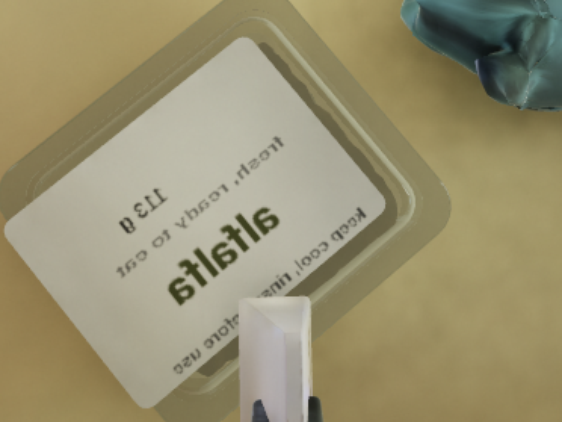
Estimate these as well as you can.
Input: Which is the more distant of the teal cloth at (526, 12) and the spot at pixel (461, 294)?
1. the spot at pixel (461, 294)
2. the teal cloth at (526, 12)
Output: 1
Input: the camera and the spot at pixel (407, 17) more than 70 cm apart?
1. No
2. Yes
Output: 1
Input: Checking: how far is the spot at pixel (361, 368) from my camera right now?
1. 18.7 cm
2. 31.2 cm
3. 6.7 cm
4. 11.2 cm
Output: 2
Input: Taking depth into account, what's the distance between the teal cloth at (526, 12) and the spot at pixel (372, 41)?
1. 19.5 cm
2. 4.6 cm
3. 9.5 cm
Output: 3
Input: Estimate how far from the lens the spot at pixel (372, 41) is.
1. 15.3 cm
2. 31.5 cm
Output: 2
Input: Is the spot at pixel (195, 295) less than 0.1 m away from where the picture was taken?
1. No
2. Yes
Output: 1
